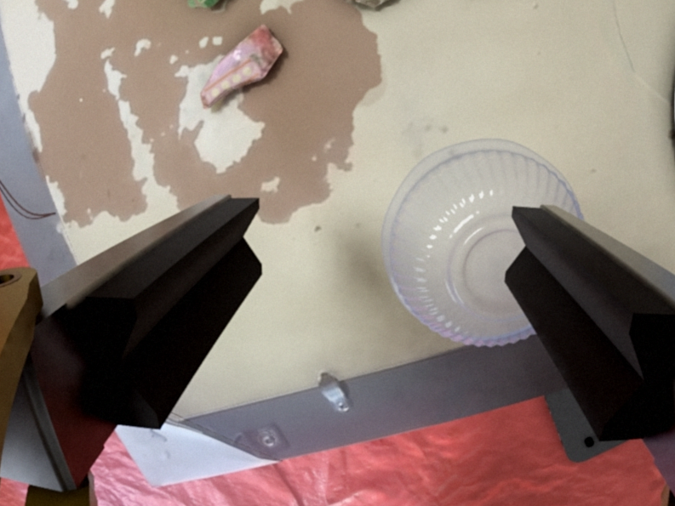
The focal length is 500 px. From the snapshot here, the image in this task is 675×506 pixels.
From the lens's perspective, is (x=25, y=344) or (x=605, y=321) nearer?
(x=25, y=344)

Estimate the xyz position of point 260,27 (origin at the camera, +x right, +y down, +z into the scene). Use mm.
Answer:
(-29, -82, 169)

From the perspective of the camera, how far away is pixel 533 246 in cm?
10.6

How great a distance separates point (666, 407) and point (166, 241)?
83 mm

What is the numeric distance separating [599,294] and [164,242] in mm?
71

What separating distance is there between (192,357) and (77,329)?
25 mm

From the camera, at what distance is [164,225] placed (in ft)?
0.305

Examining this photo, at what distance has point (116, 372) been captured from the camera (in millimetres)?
63

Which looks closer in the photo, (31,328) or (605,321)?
(31,328)

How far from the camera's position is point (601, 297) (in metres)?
0.064

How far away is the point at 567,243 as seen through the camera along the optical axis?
85 mm

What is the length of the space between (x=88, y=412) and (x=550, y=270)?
0.292 feet

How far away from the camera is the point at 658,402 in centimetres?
5.6

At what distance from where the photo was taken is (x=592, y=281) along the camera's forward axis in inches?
2.66

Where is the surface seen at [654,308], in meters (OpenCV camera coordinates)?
(0.041, 0.006, 0.055)

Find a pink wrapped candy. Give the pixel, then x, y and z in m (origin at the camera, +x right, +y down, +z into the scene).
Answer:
[255,53], at (-0.030, -0.072, 0.170)

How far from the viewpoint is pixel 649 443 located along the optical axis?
57 millimetres
